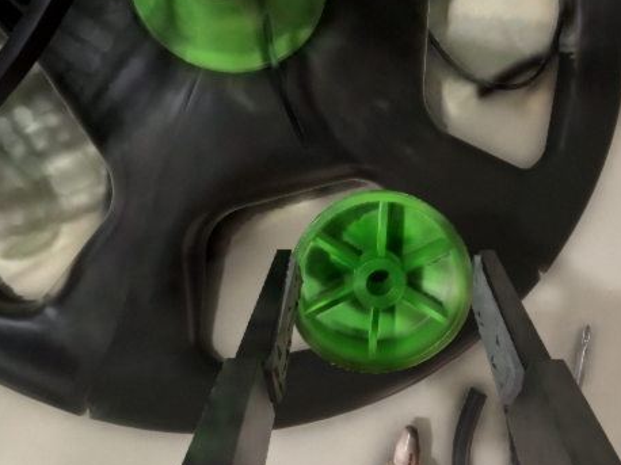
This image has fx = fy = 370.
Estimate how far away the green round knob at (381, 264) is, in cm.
11.8
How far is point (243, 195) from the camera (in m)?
0.20
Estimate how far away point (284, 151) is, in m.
0.20
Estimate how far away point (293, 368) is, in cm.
22.5
